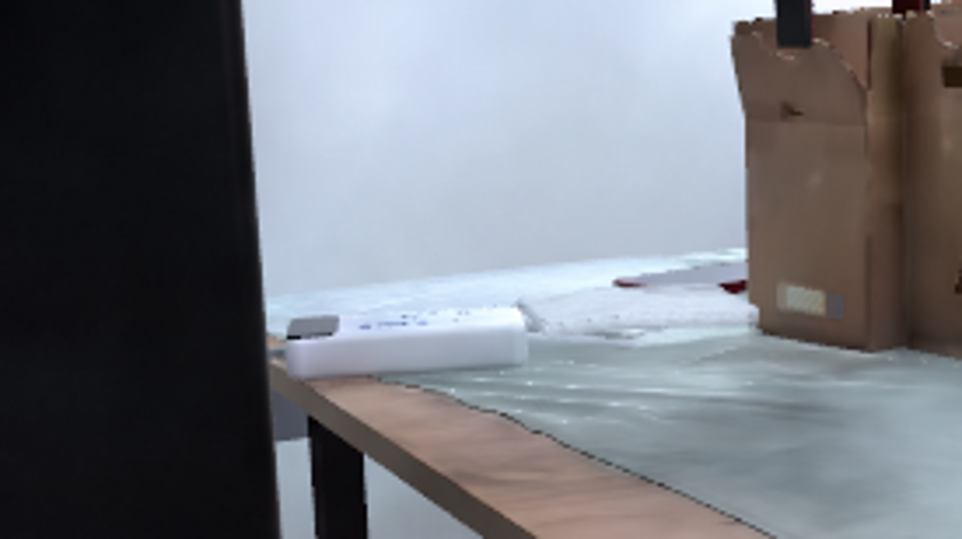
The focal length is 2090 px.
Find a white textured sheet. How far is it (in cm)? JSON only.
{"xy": [641, 306], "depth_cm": 126.5}
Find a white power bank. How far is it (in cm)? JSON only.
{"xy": [474, 330], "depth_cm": 125.8}
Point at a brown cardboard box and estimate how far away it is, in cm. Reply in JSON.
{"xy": [820, 197], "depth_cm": 125.4}
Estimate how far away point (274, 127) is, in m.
2.138
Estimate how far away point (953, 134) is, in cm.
117.8
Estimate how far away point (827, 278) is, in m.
1.259
